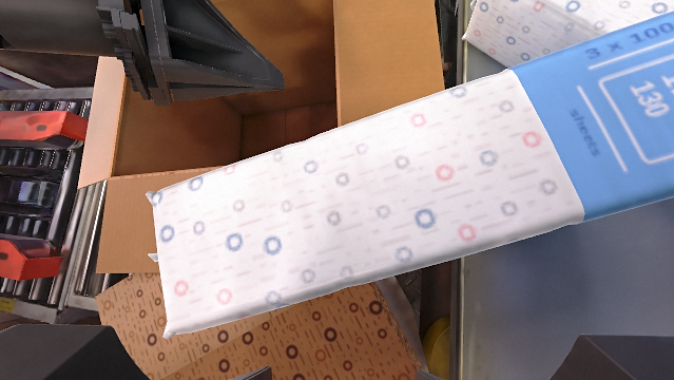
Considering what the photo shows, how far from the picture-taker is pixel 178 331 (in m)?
0.141

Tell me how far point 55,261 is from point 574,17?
1.113 m

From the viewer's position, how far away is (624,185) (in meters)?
0.116

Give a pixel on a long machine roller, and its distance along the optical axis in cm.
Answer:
(77, 211), 77.9 cm

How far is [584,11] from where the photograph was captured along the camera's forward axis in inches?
8.03

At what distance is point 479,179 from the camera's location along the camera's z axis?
0.126m

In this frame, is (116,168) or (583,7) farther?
(116,168)

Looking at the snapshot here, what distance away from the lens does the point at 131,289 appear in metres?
0.333

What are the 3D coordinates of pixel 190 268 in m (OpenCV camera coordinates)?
(-0.078, 0.042, 0.142)

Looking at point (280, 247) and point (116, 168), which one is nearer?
point (280, 247)

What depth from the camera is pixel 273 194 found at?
0.467 ft

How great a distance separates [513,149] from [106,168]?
49.3cm

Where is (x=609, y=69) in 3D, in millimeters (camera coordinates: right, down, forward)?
(130, -58, 126)

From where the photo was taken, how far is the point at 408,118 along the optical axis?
0.138 meters

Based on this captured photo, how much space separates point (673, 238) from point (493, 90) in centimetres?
26.1

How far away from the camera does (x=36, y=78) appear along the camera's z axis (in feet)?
3.350

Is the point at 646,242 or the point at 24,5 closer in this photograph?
the point at 24,5

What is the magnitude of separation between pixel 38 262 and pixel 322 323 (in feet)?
2.775
